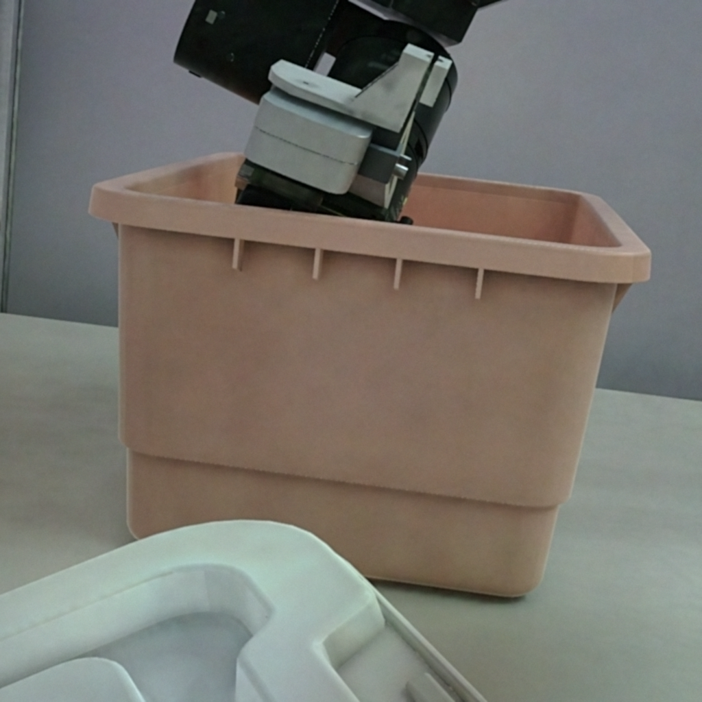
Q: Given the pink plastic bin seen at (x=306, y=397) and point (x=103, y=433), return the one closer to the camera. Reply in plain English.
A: In this photo, of the pink plastic bin seen at (x=306, y=397) and point (x=103, y=433), the one closer to the camera is the pink plastic bin seen at (x=306, y=397).
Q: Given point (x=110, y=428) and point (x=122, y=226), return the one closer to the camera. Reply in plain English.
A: In this photo, of point (x=110, y=428) and point (x=122, y=226), the one closer to the camera is point (x=122, y=226).
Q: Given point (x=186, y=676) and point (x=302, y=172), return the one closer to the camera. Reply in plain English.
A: In this photo, of point (x=186, y=676) and point (x=302, y=172), the one closer to the camera is point (x=186, y=676).
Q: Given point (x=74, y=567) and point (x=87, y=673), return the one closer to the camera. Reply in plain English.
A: In this photo, of point (x=74, y=567) and point (x=87, y=673), the one closer to the camera is point (x=87, y=673).
